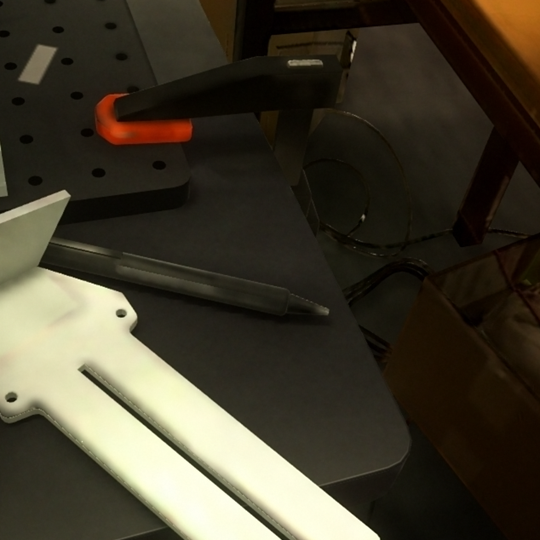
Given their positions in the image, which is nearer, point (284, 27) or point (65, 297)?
point (65, 297)

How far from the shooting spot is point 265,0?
995 millimetres

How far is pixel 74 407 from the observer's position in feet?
0.926

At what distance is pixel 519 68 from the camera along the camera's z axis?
42.7 centimetres

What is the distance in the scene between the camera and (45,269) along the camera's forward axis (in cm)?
31.9

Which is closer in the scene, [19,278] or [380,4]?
[19,278]

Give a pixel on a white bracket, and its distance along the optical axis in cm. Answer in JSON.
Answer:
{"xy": [38, 350], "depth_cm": 29.5}

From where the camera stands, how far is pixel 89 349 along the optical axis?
29.8 centimetres

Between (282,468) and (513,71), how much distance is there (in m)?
0.258

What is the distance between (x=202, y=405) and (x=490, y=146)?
1215 millimetres

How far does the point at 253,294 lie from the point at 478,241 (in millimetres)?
1305

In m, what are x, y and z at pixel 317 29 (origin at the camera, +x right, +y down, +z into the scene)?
(0.061, -0.309, 1.078)

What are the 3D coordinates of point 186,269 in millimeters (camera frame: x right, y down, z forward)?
(-32, 0, 319)

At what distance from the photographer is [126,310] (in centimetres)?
31.1

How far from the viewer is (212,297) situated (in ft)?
1.046

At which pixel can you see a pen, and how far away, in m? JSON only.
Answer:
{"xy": [269, 301], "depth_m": 0.317}

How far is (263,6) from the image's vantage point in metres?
1.001

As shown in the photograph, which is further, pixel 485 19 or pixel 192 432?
pixel 485 19

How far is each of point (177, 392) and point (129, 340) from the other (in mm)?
28
